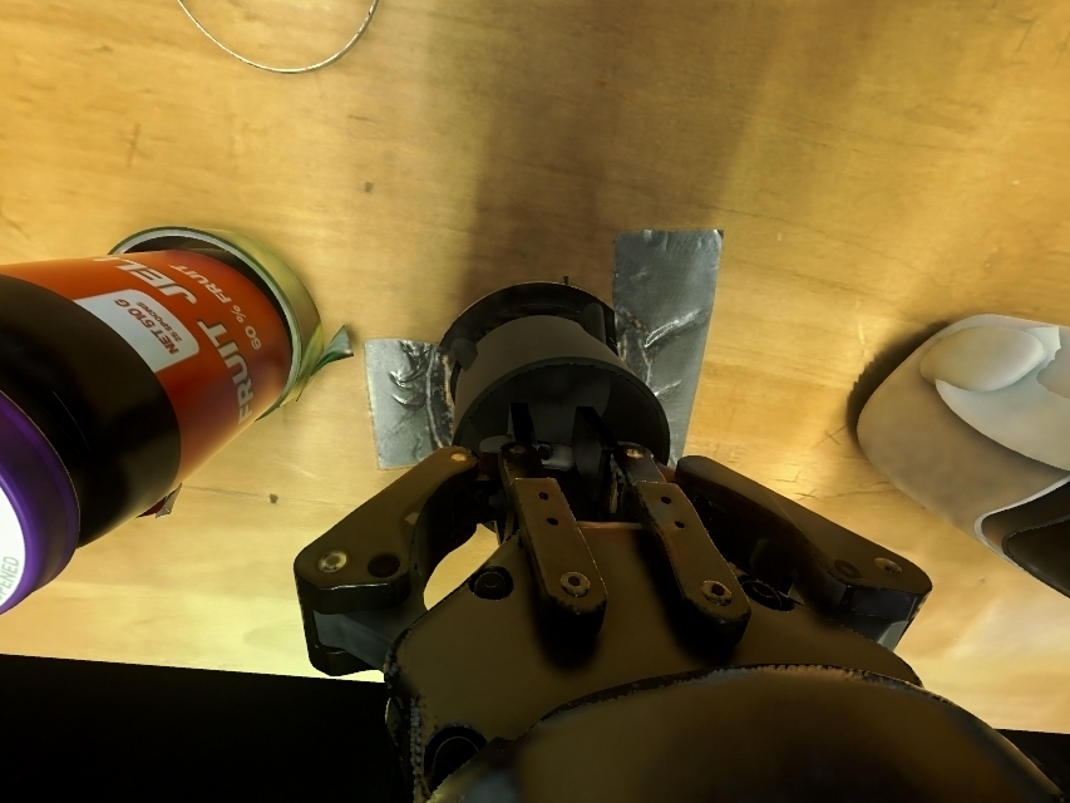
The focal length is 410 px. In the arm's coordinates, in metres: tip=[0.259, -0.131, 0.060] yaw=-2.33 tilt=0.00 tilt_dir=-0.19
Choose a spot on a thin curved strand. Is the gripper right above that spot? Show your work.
Thin curved strand: pixel (334, 59)
Going straight down, the gripper lands at: (537, 394)
Gap right in the image ≈ -0.091 m
Gap up in the image ≈ 0.128 m
Image right, in the arm's axes = (cos(yaw), sin(yaw)) = (cos(-2.33), sin(-2.33)) = (-0.688, -0.725)
Image up, in the arm's axes = (-sin(yaw), cos(yaw)) = (0.725, -0.688)
Move = gap right × image right + gap up × image up = -0.091 × (-0.688, -0.725) + 0.128 × (0.725, -0.688) = (0.155, -0.022) m
Target = tip + move = (0.259, -0.131) + (0.155, -0.022) = (0.414, -0.153) m
Distance to move = √(0.155² + (-0.022)²) = 0.157 m
Lined up (within 0.02 m)? 0.157 ≥ 0.02, so no
